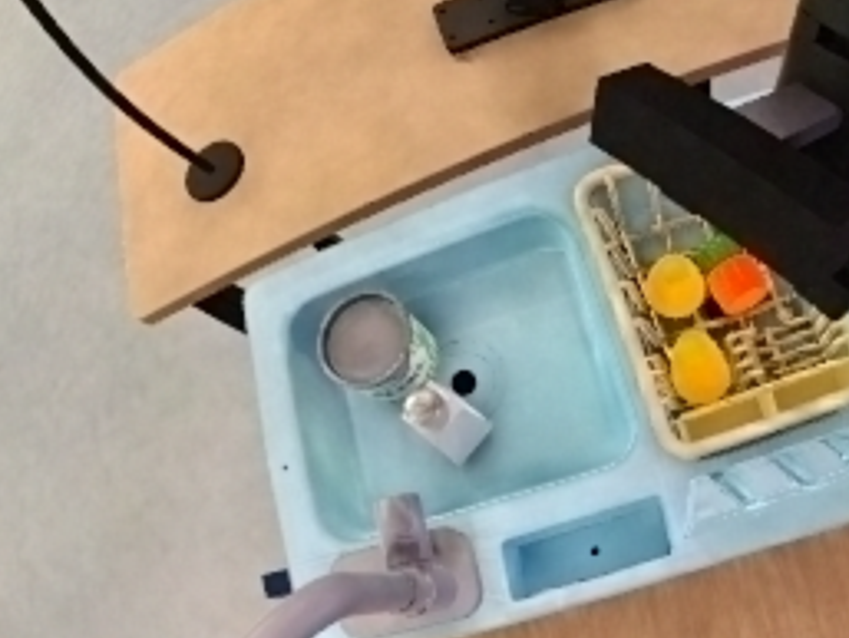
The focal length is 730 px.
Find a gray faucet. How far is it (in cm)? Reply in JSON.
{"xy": [404, 510], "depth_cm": 37.7}
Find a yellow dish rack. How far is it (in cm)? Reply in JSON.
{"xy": [791, 391], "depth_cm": 39.6}
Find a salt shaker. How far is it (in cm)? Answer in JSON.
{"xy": [421, 411], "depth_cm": 41.6}
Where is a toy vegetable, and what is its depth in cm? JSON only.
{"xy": [731, 269], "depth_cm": 40.1}
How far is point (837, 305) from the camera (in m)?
0.228
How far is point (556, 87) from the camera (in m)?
0.598
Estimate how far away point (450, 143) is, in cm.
62.3
